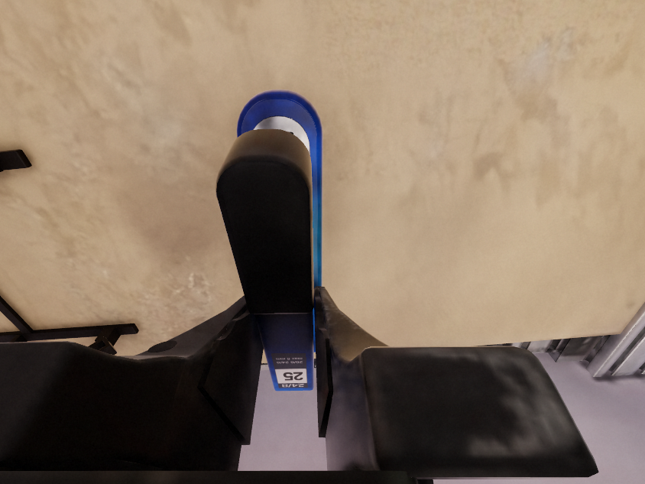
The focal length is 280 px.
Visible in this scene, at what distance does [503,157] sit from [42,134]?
274 mm

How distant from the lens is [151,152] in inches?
6.60

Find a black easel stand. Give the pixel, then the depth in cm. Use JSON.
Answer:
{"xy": [25, 333], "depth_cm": 23.7}

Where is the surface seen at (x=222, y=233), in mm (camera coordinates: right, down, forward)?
(-73, -5, 199)

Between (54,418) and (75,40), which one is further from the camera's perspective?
(75,40)

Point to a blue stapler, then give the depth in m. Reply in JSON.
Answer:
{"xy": [264, 206], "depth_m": 0.073}

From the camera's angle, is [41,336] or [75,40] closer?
[75,40]

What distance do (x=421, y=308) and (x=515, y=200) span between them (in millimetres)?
109

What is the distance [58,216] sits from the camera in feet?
0.61

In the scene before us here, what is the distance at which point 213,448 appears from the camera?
0.07 m

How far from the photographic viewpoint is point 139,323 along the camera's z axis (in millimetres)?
244

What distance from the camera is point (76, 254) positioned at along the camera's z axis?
0.662 feet

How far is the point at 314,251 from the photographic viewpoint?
0.14m

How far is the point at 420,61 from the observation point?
153 millimetres

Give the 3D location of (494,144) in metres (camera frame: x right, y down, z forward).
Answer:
(0.102, -0.057, 0.177)

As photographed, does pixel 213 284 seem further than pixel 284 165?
Yes

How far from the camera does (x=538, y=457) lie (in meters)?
0.03

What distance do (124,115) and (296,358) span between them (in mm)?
163
